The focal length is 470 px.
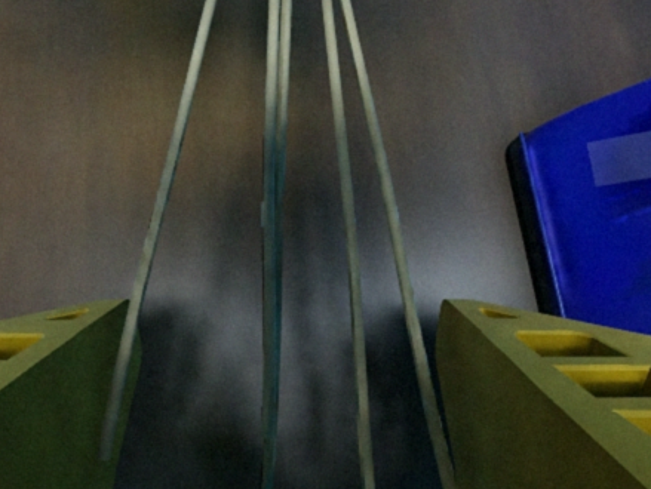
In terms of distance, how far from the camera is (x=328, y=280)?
11.9 centimetres

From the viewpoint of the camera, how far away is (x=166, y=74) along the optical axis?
126 millimetres

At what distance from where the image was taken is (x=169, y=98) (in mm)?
125

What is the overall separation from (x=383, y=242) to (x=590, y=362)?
6.7cm

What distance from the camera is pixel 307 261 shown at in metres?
0.119

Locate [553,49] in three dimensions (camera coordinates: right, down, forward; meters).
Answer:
(0.065, -0.056, 0.135)

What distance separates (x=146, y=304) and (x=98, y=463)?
0.046m

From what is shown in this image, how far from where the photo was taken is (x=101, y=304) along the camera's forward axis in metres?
0.081

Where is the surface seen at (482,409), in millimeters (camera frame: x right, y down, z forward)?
(22, 23, 69)

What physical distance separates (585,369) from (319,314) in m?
0.068

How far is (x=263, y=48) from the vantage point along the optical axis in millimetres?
130

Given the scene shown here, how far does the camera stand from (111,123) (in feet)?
0.403

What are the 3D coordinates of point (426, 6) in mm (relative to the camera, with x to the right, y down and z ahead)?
(29, -69, 135)

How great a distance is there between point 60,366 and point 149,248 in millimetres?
23

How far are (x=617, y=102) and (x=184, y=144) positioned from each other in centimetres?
10.1

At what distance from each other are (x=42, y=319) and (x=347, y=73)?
9.6 centimetres

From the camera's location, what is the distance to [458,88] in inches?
5.15

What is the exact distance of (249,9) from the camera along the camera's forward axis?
13.2 cm
